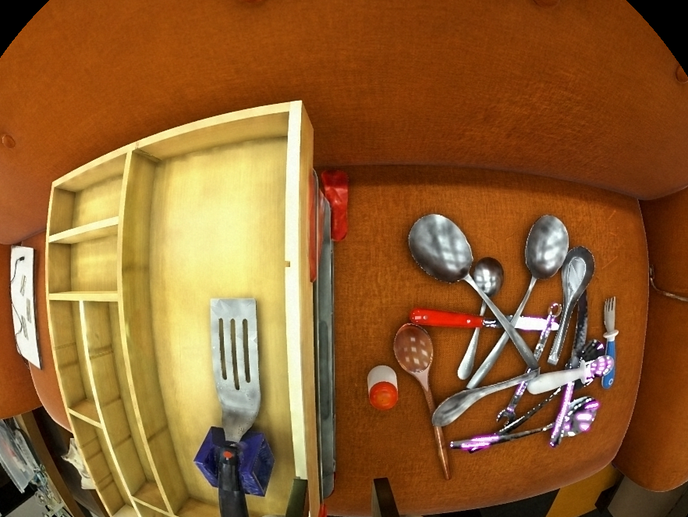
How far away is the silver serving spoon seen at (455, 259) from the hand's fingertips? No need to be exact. Close to 26 cm.
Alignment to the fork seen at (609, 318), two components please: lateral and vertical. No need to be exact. 38 cm to the right and 7 cm up.
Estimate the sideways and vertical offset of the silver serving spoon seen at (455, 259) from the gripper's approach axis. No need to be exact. To center the silver serving spoon seen at (455, 259) on the tool axis, the gripper moves 13 cm to the right and 14 cm up.
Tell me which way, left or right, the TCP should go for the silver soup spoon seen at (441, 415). For the silver soup spoon seen at (441, 415), it's right.
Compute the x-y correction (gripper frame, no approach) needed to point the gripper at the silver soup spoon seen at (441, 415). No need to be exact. In gripper coordinates, pointing the fingers straight at the silver soup spoon seen at (441, 415) calls for a shift of 12 cm to the right and 5 cm down.
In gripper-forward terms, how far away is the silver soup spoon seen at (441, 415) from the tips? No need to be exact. About 19 cm along the axis.
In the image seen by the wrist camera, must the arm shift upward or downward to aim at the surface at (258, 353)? Direction: up.
